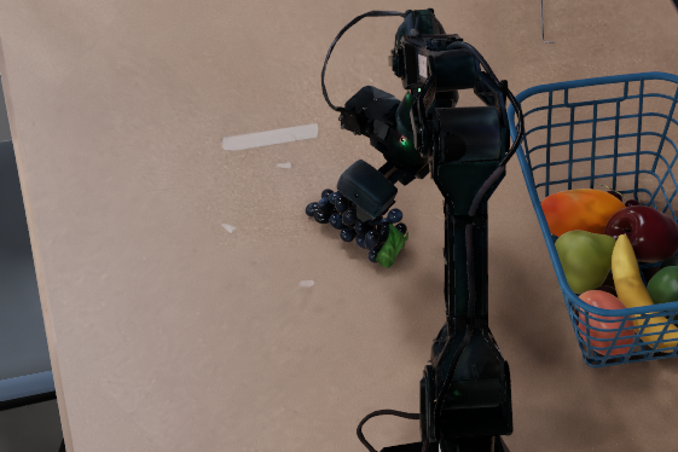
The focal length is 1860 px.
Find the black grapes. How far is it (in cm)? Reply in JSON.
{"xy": [368, 238], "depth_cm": 220.1}
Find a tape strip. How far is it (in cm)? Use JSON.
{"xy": [294, 134], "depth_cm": 236.9}
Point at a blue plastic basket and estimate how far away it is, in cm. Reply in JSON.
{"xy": [551, 248], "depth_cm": 202.9}
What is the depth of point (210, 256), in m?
2.23
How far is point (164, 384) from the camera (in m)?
2.09
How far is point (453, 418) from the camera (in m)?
1.87
